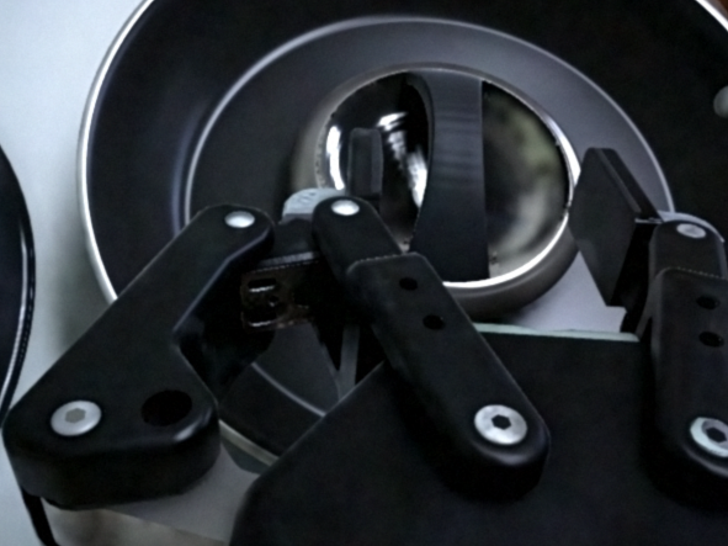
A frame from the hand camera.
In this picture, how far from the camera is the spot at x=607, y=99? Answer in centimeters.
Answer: 24.4 centimeters
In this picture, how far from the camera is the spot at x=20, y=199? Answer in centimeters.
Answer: 22.2 centimeters
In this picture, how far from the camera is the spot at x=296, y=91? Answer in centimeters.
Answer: 23.6 centimeters
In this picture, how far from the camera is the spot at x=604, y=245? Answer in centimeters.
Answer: 14.7 centimeters
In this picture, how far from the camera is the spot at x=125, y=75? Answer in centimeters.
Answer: 19.7 centimeters
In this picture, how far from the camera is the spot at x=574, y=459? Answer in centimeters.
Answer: 8.0 centimeters
